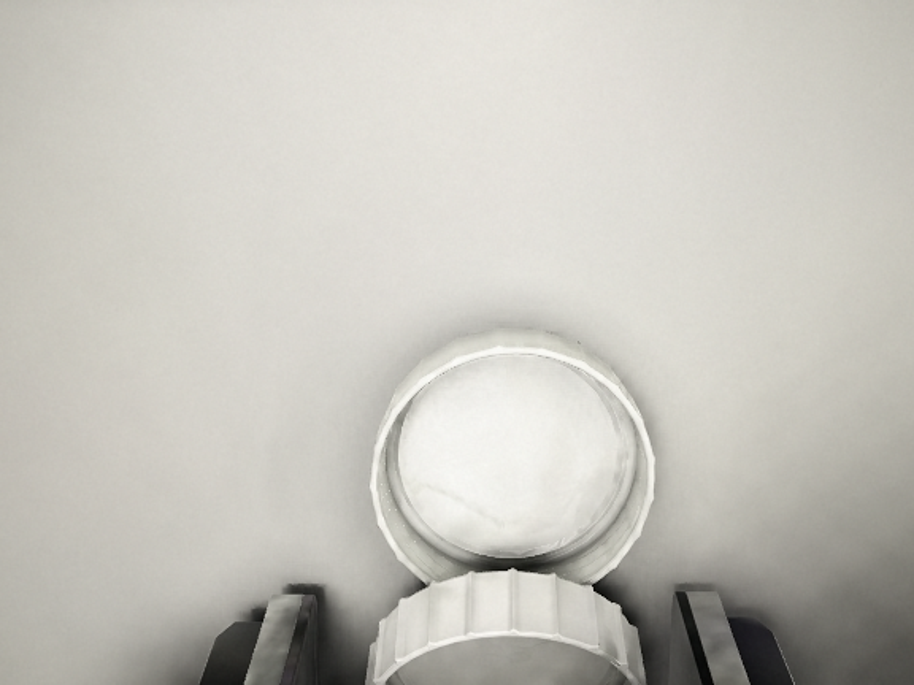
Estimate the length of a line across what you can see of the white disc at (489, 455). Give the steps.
True span: about 3.9 cm
Opposite edges: (373, 457), (653, 454)
Span in pixels = sqrt((653 - 373)^2 + (457 - 454)^2) = 280 px
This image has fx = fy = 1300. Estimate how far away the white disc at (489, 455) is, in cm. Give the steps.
Distance from the camera = focal length * true span / span in pixels = 1300 * 3.9 / 280 = 18.1 cm
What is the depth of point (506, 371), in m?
0.19
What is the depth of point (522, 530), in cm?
19.6
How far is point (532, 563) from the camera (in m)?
0.20
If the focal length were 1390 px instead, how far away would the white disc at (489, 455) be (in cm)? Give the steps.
Distance from the camera = focal length * true span / span in pixels = 1390 * 3.9 / 280 = 19.4 cm
